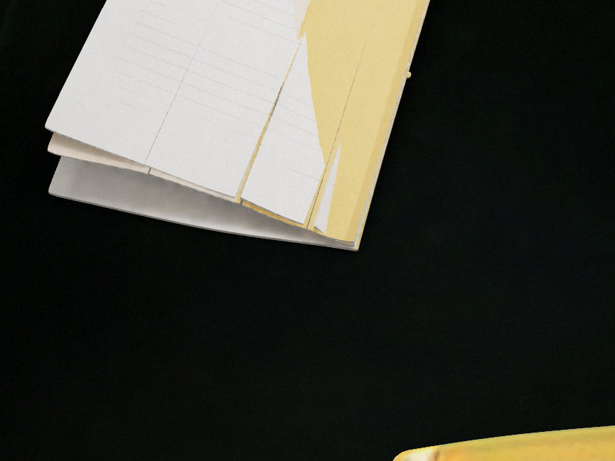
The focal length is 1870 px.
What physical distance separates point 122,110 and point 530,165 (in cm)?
20.1

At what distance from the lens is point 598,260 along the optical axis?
2.884 feet

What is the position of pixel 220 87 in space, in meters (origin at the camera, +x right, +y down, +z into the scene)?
(-0.043, -0.069, 0.907)

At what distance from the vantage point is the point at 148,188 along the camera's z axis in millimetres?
906

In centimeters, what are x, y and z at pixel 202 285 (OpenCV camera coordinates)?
(-4.9, 2.6, 87.4)

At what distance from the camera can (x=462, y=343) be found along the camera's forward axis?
85.1 cm

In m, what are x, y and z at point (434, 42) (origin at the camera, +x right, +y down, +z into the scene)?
(0.066, -0.098, 0.968)

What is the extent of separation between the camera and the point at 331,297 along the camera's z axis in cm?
86.9

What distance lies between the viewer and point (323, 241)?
0.886 meters

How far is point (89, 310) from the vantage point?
0.867 m

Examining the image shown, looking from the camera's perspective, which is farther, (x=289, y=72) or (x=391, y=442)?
(x=289, y=72)

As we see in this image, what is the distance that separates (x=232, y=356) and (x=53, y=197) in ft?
0.429

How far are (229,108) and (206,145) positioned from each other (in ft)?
0.084

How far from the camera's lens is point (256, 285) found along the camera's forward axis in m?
0.874

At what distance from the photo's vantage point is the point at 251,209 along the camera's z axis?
87.8 centimetres

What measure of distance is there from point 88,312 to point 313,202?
4.66 inches

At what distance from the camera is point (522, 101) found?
0.942 metres

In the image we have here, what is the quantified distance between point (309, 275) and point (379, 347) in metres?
0.052

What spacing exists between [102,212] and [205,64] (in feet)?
0.288
